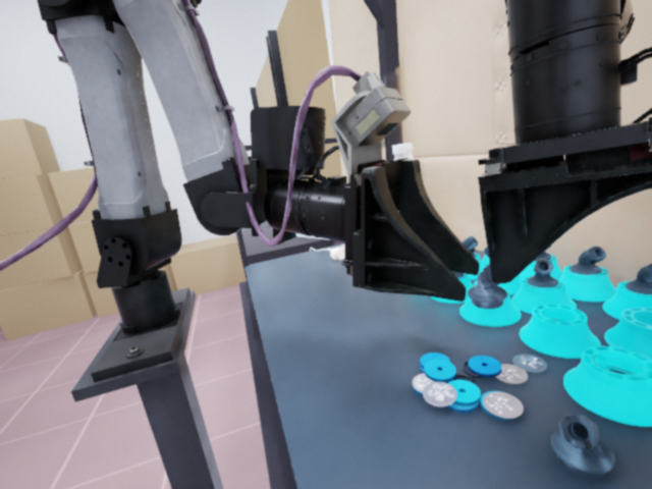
Out of the dark grey angled fitting at (580, 458) and the bright cyan disc at (465, 388), closest to the camera is the dark grey angled fitting.
Comparing the spot at (166, 41) with the spot at (510, 57), the object at greater depth is the spot at (166, 41).
From the lens, the turquoise flared ring at (571, 328) is about 11 in away.
Between the translucent grey disc at (526, 361) and the spot at (439, 113), the one that lies farther from the camera is the spot at (439, 113).
The distance between the camera and the spot at (349, 197) comes out to 11 in.
The Euclidean distance from the bright cyan disc at (465, 388) to the translucent grey disc at (526, 361) measures 3 in.
